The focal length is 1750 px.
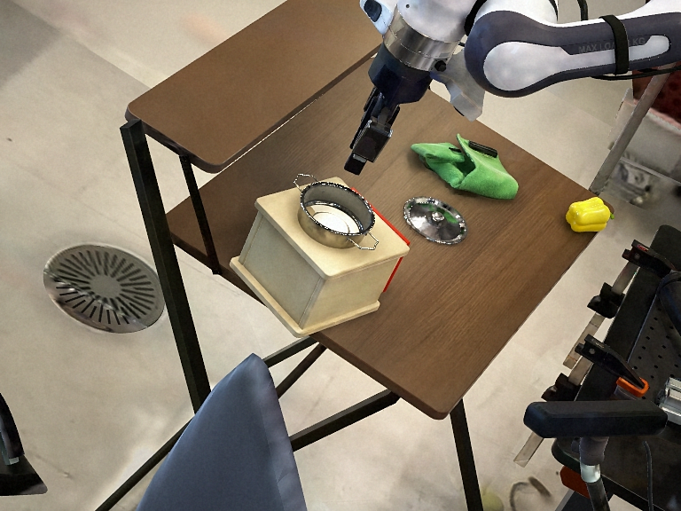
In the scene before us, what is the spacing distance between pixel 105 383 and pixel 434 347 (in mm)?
922

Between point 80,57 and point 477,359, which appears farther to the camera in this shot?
point 80,57

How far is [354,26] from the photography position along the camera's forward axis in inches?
100.26

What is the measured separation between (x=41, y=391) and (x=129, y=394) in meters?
0.158

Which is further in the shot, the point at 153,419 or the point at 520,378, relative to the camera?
the point at 520,378

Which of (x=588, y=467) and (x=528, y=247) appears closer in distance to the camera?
(x=588, y=467)

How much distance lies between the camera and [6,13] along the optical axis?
3723 millimetres

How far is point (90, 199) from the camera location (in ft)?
11.065

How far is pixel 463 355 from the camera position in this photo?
2.284 m

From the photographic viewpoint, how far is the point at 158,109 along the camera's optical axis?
87.86 inches

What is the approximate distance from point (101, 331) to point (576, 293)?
1.107 metres

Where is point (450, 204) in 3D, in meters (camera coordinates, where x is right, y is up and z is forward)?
(0.160, 0.074, 2.526)

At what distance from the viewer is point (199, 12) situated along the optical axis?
3993 millimetres

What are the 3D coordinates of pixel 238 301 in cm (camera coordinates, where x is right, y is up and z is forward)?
(-19.2, -8.6, 330.8)

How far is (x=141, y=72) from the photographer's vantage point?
12.274 feet

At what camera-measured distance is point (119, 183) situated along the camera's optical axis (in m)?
3.439

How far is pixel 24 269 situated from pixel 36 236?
0.321 feet

